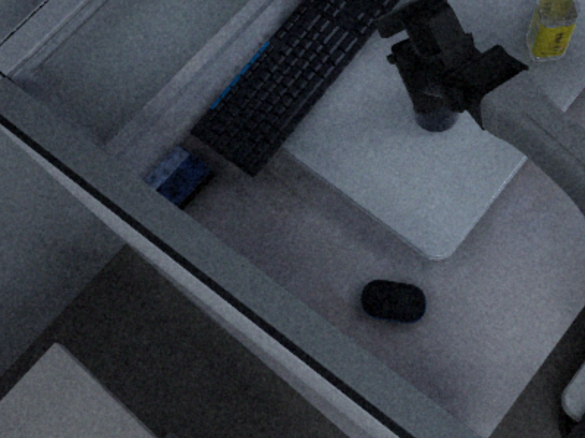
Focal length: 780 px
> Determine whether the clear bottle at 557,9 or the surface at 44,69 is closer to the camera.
The surface at 44,69.
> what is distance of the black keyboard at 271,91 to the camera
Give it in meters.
1.215 m.
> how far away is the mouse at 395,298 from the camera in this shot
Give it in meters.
1.122 m.
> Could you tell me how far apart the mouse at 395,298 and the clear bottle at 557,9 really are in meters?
0.470 m.
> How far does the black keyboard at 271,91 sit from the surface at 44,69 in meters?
0.391 m.
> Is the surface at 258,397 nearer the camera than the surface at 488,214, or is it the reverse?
The surface at 488,214.
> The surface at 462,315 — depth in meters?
1.136 m.
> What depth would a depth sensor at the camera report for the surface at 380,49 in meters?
1.237 m.
